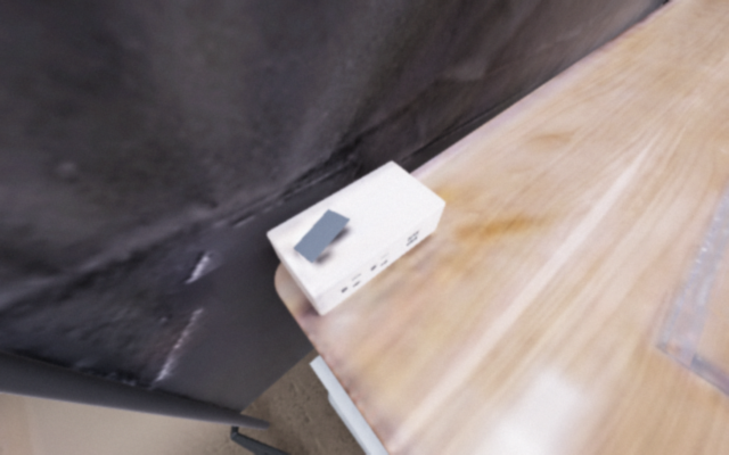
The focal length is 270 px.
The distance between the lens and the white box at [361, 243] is 0.21 m.
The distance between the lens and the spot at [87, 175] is 0.15 m.
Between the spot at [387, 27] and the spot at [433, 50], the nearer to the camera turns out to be the spot at [387, 27].
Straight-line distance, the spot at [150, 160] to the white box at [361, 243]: 0.15 m.
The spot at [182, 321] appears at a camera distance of 0.28 m.
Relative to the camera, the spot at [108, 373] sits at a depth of 0.26 m.
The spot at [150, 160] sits 0.17 m from the camera.
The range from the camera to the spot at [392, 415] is 0.19 m.
